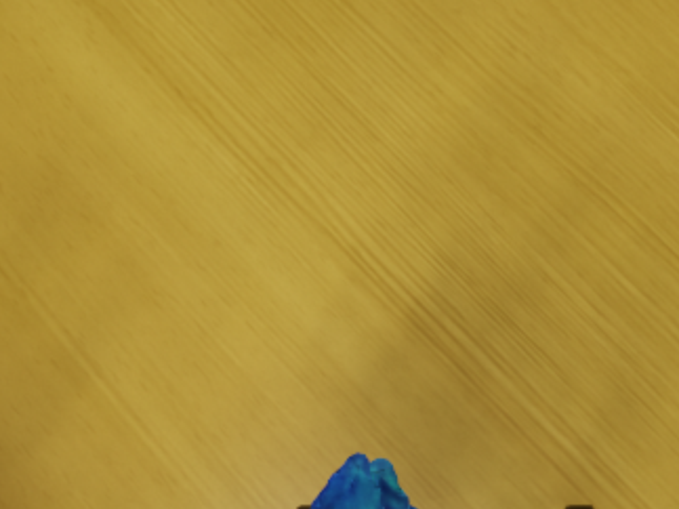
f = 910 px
camera to point x=150, y=144 distance pls
[centimeters] Just the number. 49.6
How far away from the viewer does point x=671, y=55 sit, in centimeters? Just the number. 50.7
Report the depth value at point x=265, y=352. [centimeters] Just the number. 46.8
From this vantage point, how far off is point x=406, y=55, in centimeters? Just the number. 50.8
How far is point x=406, y=55 from point x=265, y=352, in centimeters? Just the number. 18.3
Does the gap between the lens and point x=566, y=64 exceed 29 centimetres? yes
